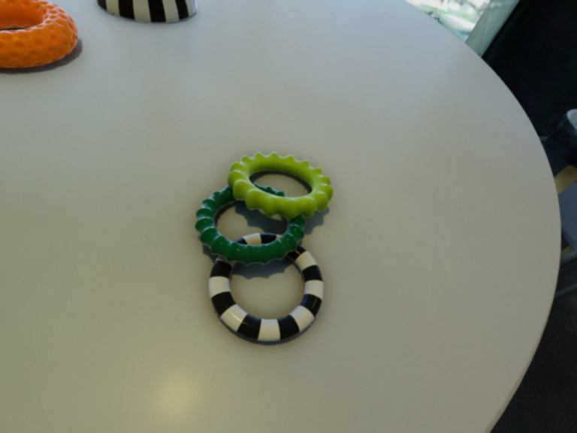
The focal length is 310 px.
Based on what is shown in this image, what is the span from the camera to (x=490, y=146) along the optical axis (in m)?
0.301

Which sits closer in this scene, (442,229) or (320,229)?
(320,229)

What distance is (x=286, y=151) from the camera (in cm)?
23.9

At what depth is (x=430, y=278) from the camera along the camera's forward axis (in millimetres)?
192

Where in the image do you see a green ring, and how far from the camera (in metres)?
[207, 232], 0.163 metres

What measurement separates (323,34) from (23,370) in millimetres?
418

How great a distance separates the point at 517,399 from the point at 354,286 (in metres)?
1.386

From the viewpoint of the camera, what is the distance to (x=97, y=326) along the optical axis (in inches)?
5.53

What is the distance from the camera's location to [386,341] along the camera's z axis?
0.162 m

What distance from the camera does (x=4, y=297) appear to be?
0.461 feet

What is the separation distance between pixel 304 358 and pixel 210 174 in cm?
13.0

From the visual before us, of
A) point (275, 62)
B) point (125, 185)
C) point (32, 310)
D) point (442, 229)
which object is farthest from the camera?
point (275, 62)

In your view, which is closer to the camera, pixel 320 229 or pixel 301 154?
pixel 320 229

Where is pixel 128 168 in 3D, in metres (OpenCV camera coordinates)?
(-0.103, -0.031, 0.199)

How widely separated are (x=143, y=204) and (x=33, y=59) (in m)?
0.160

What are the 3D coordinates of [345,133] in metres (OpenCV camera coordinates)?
(0.049, -0.072, 0.268)

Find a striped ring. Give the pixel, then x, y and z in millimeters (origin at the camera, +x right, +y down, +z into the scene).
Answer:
[273,332], at (-7, 55, 146)

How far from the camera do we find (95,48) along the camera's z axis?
27.3 centimetres

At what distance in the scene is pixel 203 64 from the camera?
292mm
